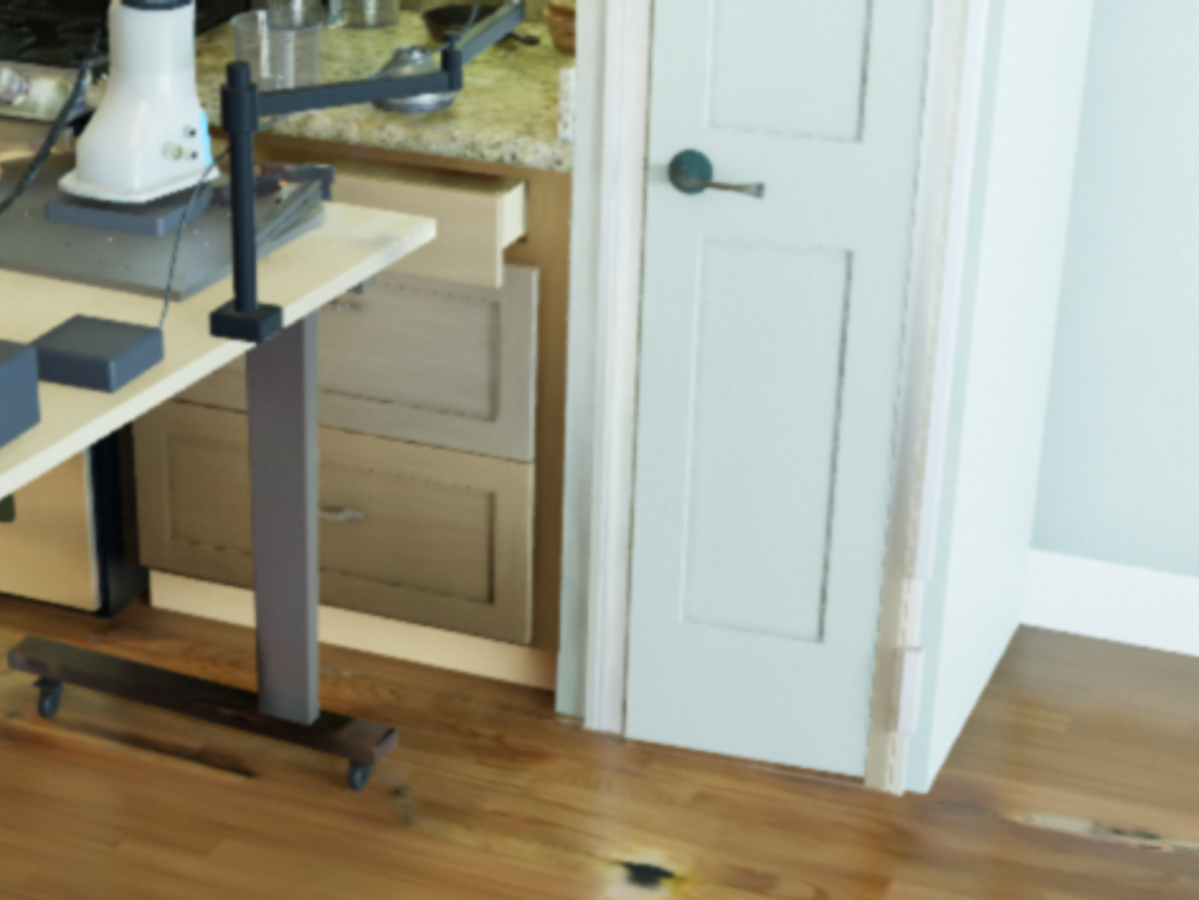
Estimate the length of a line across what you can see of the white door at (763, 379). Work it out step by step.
Real size ~ 36.4 cm
Edge pixels: (638, 371), (899, 389)
Apparent size = sqrt((899 - 638)**2 + (389 - 371)**2) = 262 px
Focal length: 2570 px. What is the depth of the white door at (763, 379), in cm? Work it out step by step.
Depth = focal length * real size / apparent size = 2570 * 36.4 / 262 = 357.1 cm
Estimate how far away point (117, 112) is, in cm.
334.4
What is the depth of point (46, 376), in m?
2.892
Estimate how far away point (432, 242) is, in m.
3.551
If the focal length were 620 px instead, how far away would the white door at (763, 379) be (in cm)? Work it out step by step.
Depth = focal length * real size / apparent size = 620 * 36.4 / 262 = 86.1 cm
